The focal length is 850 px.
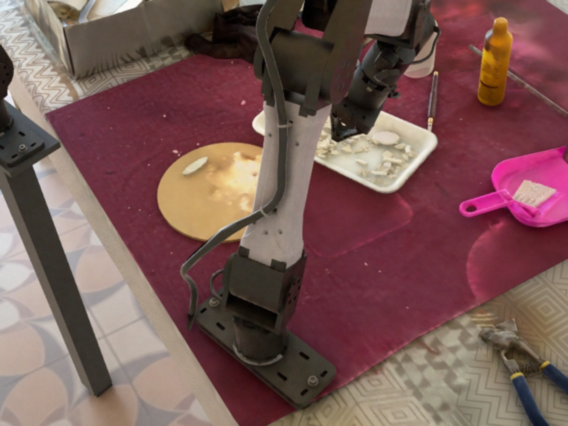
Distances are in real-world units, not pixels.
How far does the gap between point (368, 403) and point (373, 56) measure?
1.480ft

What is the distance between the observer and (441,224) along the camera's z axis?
4.010 feet

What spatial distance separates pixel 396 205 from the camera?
1251 mm

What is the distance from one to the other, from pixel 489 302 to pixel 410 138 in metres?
0.321

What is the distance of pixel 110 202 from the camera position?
128.3 cm

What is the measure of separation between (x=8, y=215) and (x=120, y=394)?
27.56 inches

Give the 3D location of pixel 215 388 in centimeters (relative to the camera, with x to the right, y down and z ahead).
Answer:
(-8.5, 21.9, 105.8)

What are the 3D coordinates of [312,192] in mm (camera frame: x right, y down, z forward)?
(43, -31, 1277)

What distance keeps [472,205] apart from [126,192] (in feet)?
1.695

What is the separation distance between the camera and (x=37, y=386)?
78.89 inches

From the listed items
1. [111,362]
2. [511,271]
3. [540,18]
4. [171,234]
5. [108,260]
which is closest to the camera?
[511,271]

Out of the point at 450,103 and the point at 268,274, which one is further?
the point at 450,103

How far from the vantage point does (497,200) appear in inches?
48.02

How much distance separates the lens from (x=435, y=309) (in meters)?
1.123

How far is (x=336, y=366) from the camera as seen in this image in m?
1.071

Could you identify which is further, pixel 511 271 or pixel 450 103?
pixel 450 103

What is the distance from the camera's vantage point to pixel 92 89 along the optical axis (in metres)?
1.470
